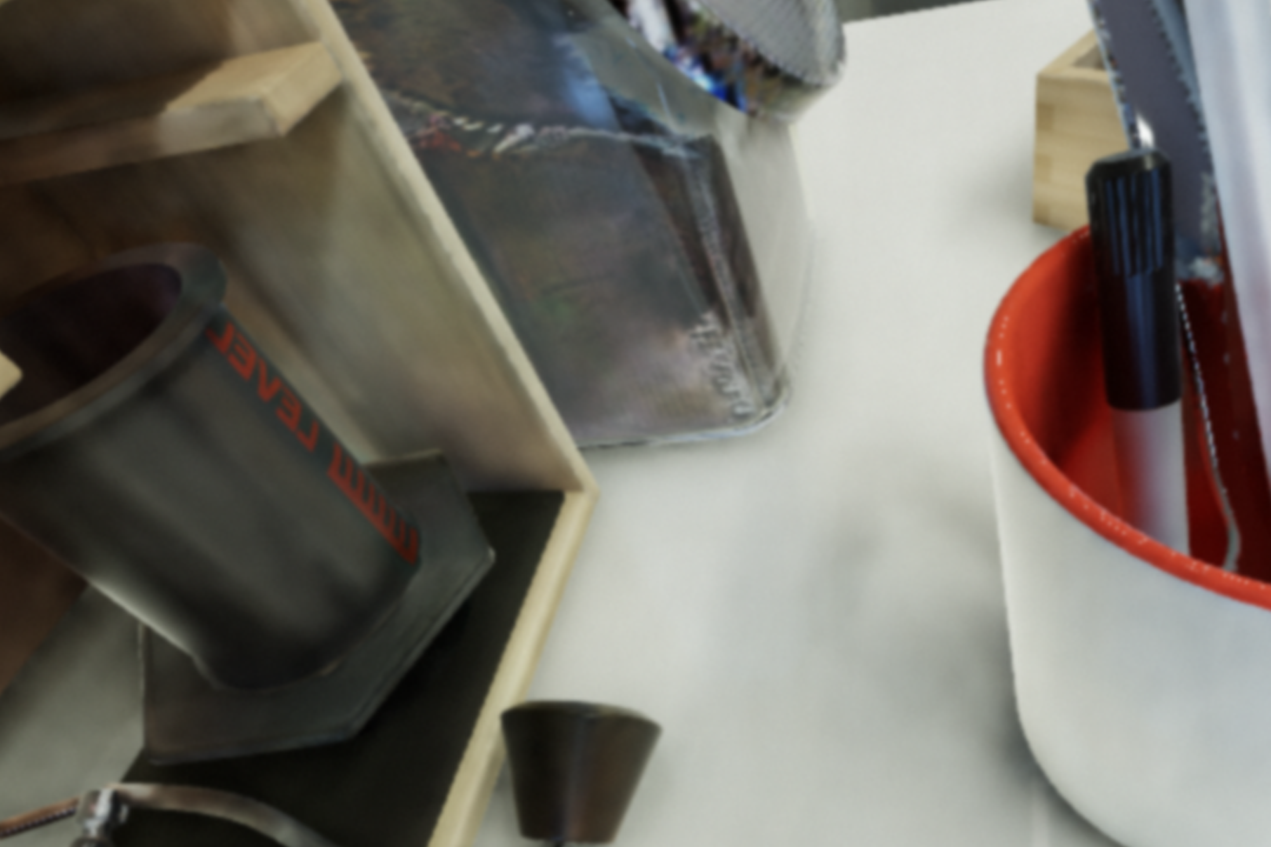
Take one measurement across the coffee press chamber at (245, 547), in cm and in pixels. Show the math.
True size ≈ 13.3 cm
Endpoints: (28, 289), (390, 719)
Size in the image = sqrt((390 - 28)^2 + (719 - 289)^2) = 562 px
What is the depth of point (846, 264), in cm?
34.6
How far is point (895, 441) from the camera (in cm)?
27.3
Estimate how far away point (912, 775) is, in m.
0.199
